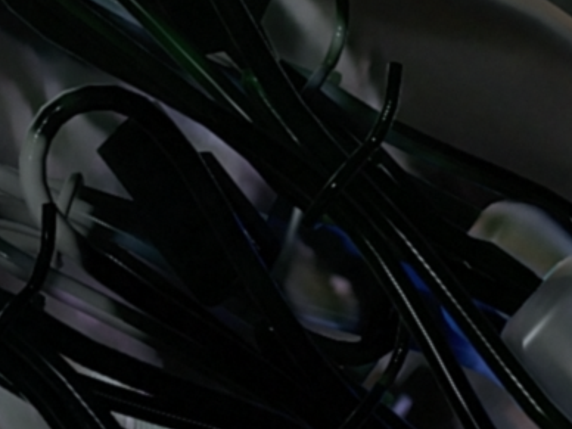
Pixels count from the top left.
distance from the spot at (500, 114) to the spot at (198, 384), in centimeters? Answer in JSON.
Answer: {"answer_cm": 8.0}
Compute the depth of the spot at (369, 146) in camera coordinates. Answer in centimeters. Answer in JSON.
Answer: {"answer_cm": 29.9}
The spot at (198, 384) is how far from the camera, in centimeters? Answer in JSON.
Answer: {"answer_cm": 30.1}
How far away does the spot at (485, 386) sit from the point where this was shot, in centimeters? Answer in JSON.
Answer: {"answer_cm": 34.9}
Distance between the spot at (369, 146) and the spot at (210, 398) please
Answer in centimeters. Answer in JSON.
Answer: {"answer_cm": 4.3}
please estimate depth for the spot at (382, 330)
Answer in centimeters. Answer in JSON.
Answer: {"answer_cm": 32.1}
